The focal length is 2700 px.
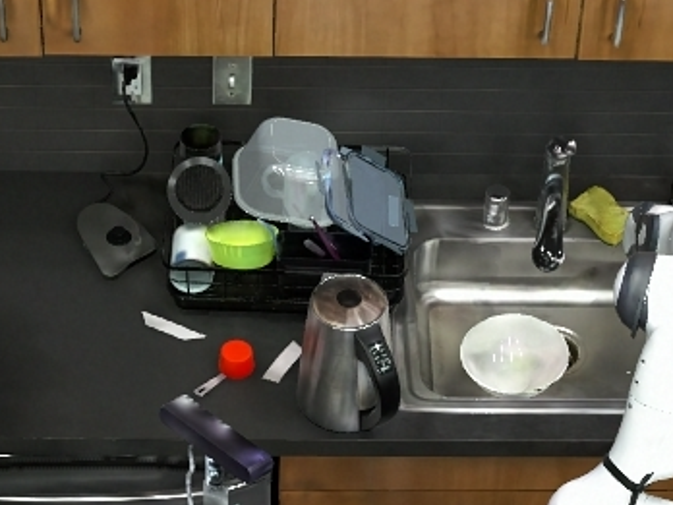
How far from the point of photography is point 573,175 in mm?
4638

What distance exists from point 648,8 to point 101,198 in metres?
1.059

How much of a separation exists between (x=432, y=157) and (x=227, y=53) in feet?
2.164

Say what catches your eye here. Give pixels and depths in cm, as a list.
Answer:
- clear plastic container [285, 157]: 427.8 cm
- dark gray ribbed disc [190, 190]: 435.7 cm
- silver kettle [343, 362]: 408.9 cm

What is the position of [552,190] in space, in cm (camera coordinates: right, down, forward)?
(34.4, -9.9, 430.9)

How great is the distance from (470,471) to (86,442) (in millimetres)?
610

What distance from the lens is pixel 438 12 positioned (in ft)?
13.140

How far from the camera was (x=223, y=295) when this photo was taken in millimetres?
4382

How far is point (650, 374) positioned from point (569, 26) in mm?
678

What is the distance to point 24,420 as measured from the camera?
165.05 inches

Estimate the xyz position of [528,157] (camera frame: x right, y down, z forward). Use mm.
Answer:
(328, -162, 4609)

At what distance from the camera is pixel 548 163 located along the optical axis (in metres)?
4.439

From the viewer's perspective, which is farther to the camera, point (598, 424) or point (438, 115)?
point (438, 115)

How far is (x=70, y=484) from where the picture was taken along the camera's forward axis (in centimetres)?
424.1

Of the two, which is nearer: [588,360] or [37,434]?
[37,434]

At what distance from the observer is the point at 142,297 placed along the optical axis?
4.395 meters

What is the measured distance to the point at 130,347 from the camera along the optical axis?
431.3 centimetres
